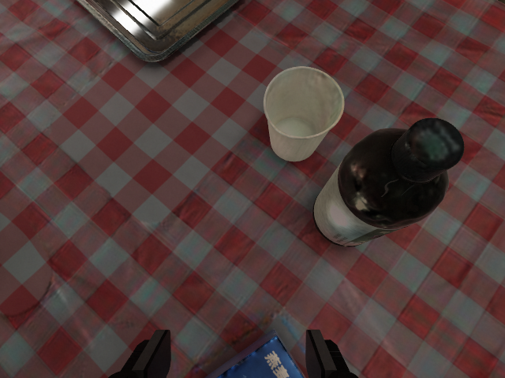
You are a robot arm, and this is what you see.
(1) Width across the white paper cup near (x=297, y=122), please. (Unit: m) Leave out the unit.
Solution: 0.070
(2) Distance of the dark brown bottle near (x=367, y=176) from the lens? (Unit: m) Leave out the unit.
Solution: 0.195
